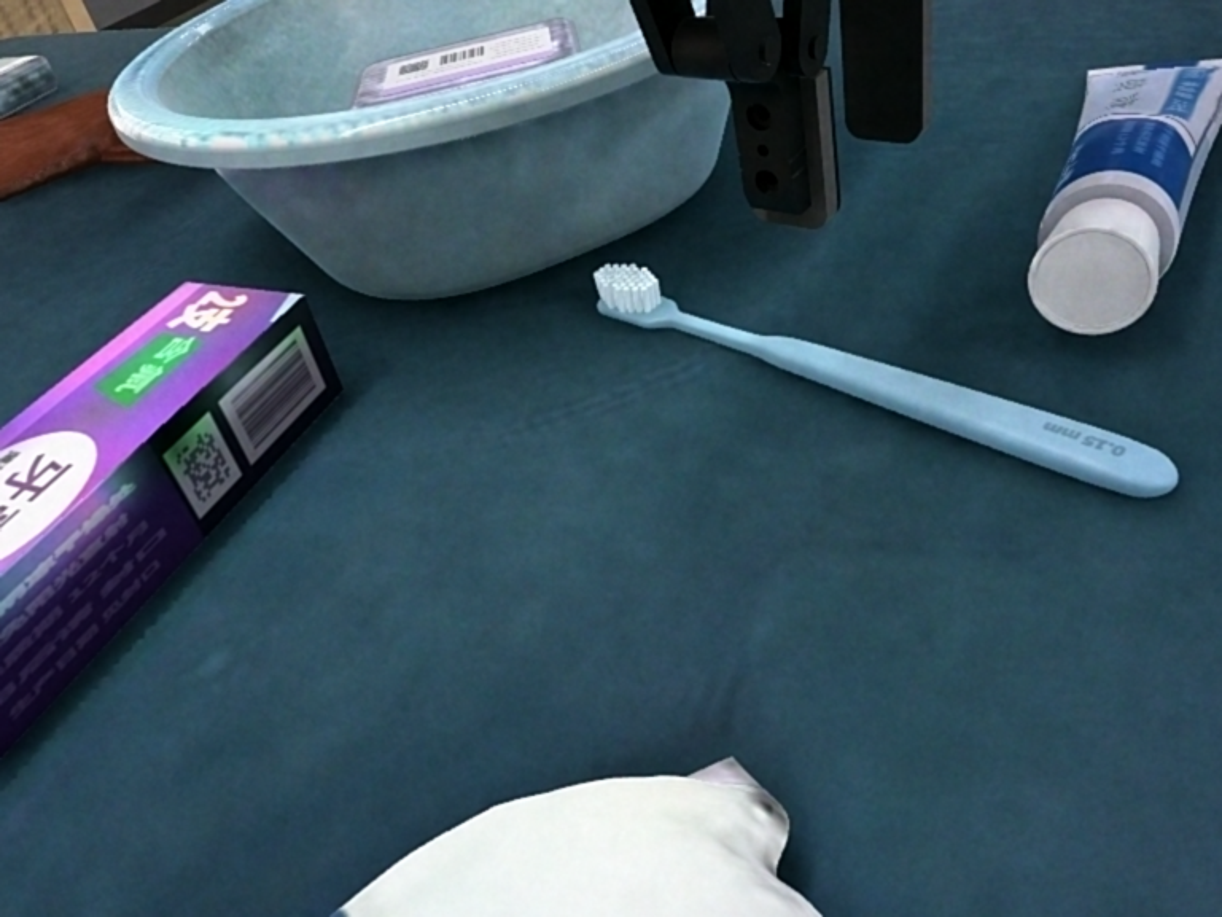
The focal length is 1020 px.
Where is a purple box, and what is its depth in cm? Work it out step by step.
Pixel: (158, 483)
Edges: (25, 409), (186, 558)
Span in pixels = √((186 - 25)² + (558 - 409)²) = 219 px
Real span ≈ 6.6 cm
Depth = focal length · real span / span in pixels = 1020 · 6.6 / 219 = 30.7 cm
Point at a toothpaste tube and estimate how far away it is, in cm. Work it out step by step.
Pixel: (1171, 112)
Edges: (1075, 138), (1199, 177)
Span in pixels = √((1199 - 1075)² + (177 - 138)²) = 130 px
Real span ≈ 4.1 cm
Depth = focal length · real span / span in pixels = 1020 · 4.1 / 130 = 32.2 cm
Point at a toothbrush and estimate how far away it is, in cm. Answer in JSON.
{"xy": [1093, 456], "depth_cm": 24.5}
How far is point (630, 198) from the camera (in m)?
0.369
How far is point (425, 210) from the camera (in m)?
0.337
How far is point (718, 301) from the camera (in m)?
0.344
